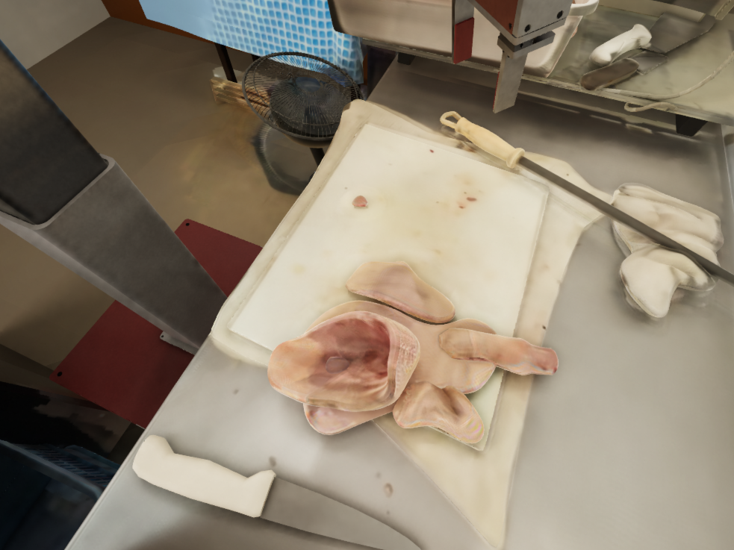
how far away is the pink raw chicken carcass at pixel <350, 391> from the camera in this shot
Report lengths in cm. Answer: Approximately 30.6 centimeters.
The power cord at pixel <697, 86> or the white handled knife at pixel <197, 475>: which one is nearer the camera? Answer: The white handled knife is the nearer one.
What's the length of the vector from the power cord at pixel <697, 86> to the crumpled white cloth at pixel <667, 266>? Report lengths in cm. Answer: Somewhere around 27.6 centimeters.
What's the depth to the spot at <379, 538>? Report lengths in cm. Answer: Close to 27.9 centimeters.
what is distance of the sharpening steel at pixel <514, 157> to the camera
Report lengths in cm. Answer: Maybe 45.9 centimeters.
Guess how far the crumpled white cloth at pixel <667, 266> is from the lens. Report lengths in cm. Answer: I'd say 36.4 centimeters.
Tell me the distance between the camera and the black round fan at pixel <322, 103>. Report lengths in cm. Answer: About 115.0 centimeters from the camera.
